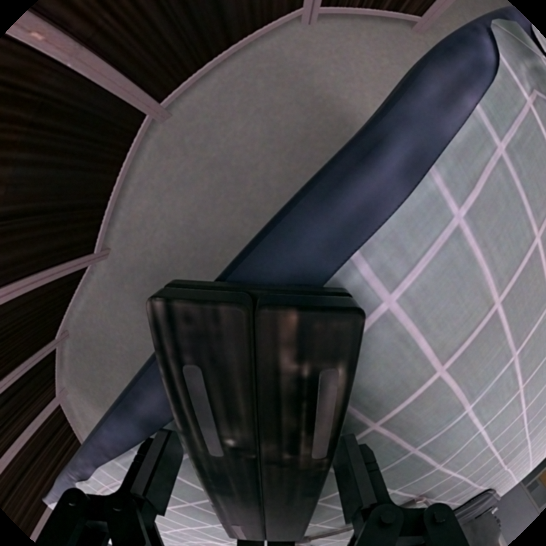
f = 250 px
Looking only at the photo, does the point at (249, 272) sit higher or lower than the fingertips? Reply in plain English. The point at (249, 272) is higher in the photo.
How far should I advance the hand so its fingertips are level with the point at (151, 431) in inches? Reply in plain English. Looking down the gripper's axis, the fingertips are behind the point at (151, 431) by 0.2 inches.
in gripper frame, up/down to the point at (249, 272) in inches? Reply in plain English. The up/down offset of the point at (249, 272) from the tool axis, in the tool frame, is 3.1 inches up.
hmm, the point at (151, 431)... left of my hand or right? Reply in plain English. The lateral correction needed for the point at (151, 431) is to the left.
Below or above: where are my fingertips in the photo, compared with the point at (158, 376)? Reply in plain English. The fingertips appear below the point at (158, 376) in the photo.
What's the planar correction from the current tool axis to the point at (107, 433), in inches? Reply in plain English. The in-plane displacement from the gripper axis to the point at (107, 433) amounts to 3.6 inches left and 0.9 inches down.
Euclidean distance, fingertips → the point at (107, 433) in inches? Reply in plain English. Distance from the fingertips to the point at (107, 433): 3.7 inches.
